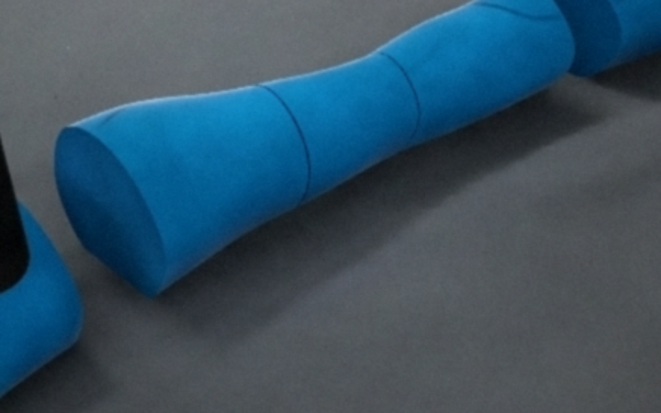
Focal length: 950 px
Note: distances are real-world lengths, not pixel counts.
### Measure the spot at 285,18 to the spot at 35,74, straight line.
roughly 6.5 centimeters

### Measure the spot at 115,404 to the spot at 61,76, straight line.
roughly 10.8 centimeters

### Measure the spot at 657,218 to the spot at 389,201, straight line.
roughly 5.0 centimeters

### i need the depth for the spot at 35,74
roughly 22.7 centimeters

